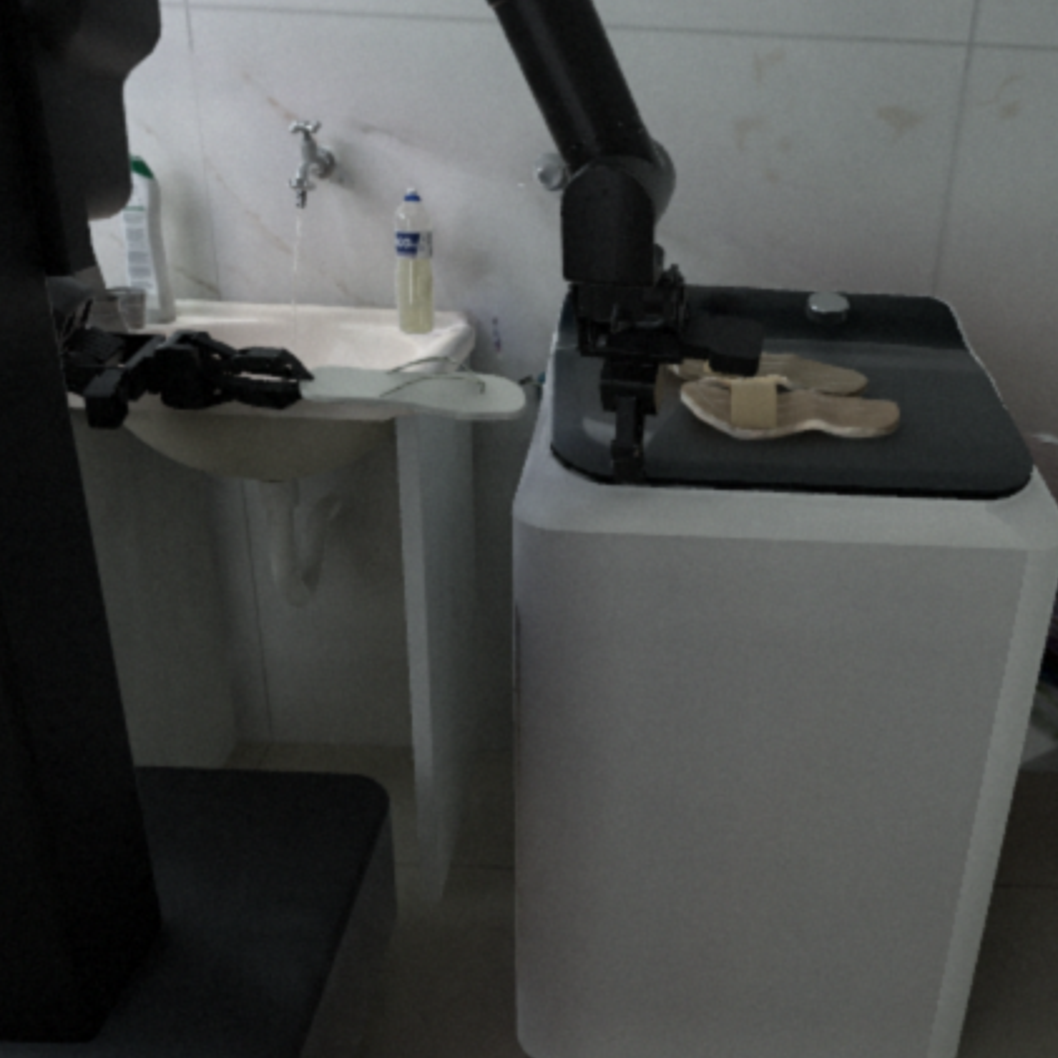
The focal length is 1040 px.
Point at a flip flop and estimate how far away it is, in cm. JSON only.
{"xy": [508, 403], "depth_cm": 123.5}
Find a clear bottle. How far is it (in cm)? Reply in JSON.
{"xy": [418, 242], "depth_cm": 163.7}
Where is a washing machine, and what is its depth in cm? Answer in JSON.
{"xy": [745, 870], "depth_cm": 128.2}
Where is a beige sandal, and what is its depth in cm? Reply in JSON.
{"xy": [787, 410], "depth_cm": 120.8}
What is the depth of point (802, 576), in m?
1.127
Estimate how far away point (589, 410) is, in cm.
122.8
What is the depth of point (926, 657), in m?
1.166
